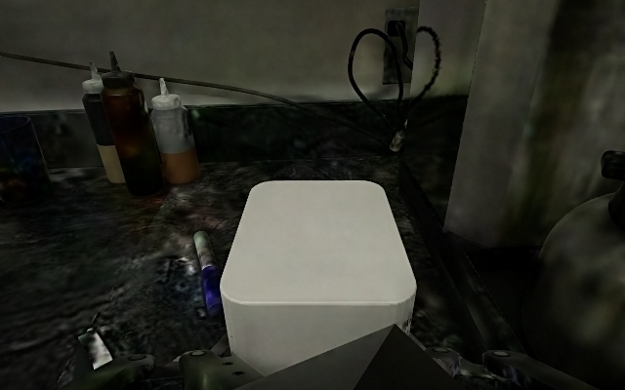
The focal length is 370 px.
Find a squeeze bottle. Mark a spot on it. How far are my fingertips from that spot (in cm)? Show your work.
Where the fingertips would meet: pixel (317, 349), depth ≈ 17.7 cm
Squeeze bottle: pixel (173, 119), depth ≈ 54.3 cm
Ahead = object depth - fingertip depth = 54.3 - 17.7 = 36.6 cm
Right of the fingertips ≈ -20.7 cm
Down from the fingertips ≈ -18.5 cm
Total distance = √(ahead² + right² + down²) = √(36.6² + (-20.7)² + (-18.5)²) = 45.9 cm
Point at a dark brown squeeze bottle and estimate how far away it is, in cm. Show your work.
Pixel: (129, 102)
Edge pixels: (109, 51), (150, 194)
Apparent size = √((150 - 109)² + (194 - 51)²) = 149 px
True size ≈ 20.5 cm
Distance from the camera = focal length × true size / apparent size = 370 × 20.5 / 149 = 50.9 cm
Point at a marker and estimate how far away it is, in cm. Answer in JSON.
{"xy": [210, 258], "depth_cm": 41.0}
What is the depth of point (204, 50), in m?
0.593
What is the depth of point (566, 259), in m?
0.258
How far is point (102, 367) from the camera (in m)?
0.112
